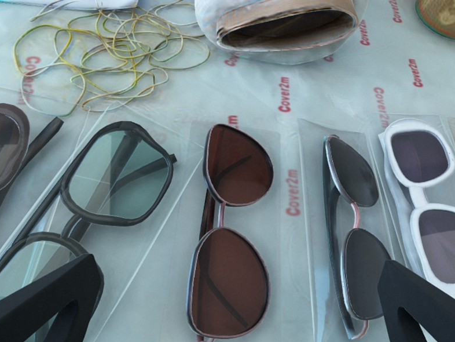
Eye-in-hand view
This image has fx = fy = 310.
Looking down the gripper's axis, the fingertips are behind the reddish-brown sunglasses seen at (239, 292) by 4.6 cm.
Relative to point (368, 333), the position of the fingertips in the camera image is higher.
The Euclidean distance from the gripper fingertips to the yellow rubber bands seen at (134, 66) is 21.7 cm.
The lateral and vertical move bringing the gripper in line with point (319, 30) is 6.0 cm to the right and 5.8 cm up.
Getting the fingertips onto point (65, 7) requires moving 15.9 cm to the left, 7.3 cm up and 23.5 cm forward.
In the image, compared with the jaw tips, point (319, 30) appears higher.
